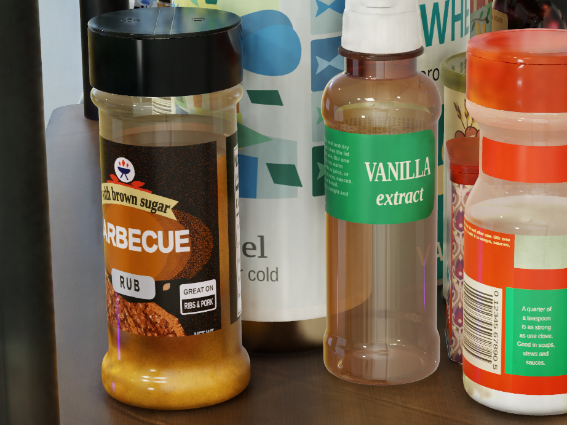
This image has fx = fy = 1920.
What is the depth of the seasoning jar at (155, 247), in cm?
69.2
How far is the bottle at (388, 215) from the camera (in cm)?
70.3
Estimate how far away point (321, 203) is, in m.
0.73
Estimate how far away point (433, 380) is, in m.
0.72
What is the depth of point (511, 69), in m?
0.65
